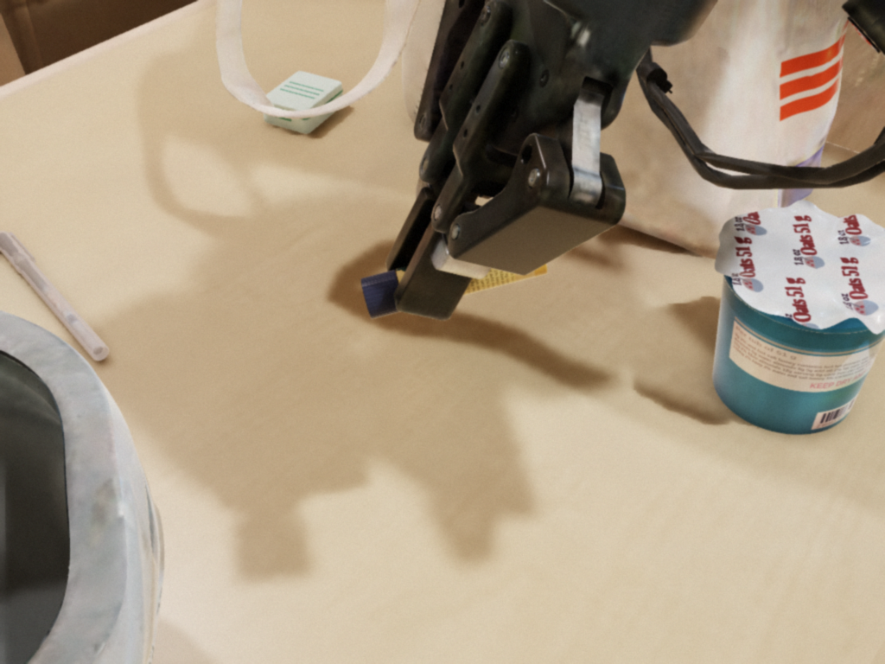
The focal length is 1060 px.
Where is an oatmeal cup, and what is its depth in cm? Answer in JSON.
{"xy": [829, 335], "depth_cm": 48.4}
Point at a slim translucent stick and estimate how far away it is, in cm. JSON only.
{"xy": [82, 328], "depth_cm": 58.8}
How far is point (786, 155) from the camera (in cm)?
64.9
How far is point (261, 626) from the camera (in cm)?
45.6
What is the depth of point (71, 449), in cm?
35.4
